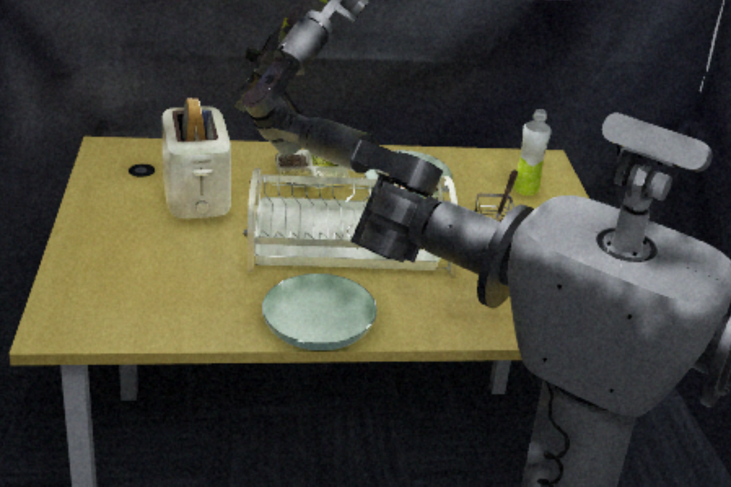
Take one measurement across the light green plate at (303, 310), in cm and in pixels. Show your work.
True size: about 21.1 cm
Opposite edges: (262, 311), (376, 311)
Size in pixels = 376 - 262 = 114 px
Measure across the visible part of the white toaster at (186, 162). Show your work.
True size: about 14.2 cm
Opposite edges: (162, 162), (230, 162)
Size in pixels = 230 - 162 = 68 px
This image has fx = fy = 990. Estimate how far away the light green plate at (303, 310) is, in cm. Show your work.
Depth = focal length * true size / size in pixels = 990 * 21.1 / 114 = 183.2 cm
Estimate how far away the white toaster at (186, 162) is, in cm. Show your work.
Depth = focal length * true size / size in pixels = 990 * 14.2 / 68 = 206.7 cm
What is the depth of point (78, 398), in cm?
182.6
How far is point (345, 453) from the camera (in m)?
2.570
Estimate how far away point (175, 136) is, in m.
2.077
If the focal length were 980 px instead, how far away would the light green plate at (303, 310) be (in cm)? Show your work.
Depth = focal length * true size / size in pixels = 980 * 21.1 / 114 = 181.4 cm
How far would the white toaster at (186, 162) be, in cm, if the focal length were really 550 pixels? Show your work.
Depth = focal length * true size / size in pixels = 550 * 14.2 / 68 = 114.9 cm
